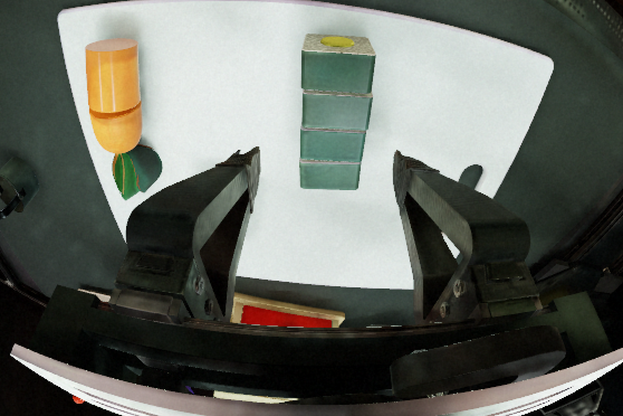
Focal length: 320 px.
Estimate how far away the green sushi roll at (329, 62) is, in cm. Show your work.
Physical span ≈ 3.6 cm
Edges: (301, 61), (375, 65)
Apparent span = sqrt((375 - 301)^2 + (65 - 61)^2) = 74 px
Depth = focal length * physical span / apparent span = 320 * 3.6 / 74 = 15.6 cm
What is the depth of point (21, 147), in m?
0.242
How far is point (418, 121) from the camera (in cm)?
20.9
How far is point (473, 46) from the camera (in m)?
0.174
